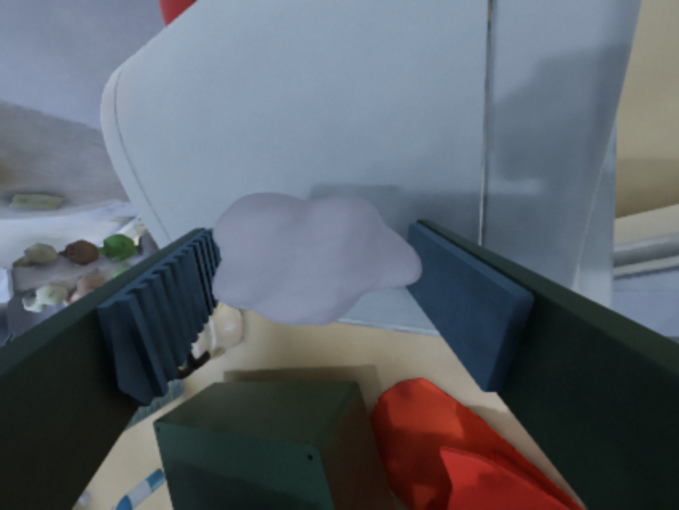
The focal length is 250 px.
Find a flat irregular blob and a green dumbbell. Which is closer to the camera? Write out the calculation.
Flat irregular blob: pixel (290, 243), depth ~ 6.8 cm
Green dumbbell: pixel (117, 247), depth ~ 74.7 cm
Depths: 6.8 < 74.7
Answer: flat irregular blob
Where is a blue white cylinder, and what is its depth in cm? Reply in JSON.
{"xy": [129, 499], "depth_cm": 101.3}
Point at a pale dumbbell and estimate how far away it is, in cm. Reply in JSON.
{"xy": [35, 255], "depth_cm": 61.0}
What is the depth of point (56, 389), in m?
0.034
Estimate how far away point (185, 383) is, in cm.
97.0
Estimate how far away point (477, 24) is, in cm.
6.6
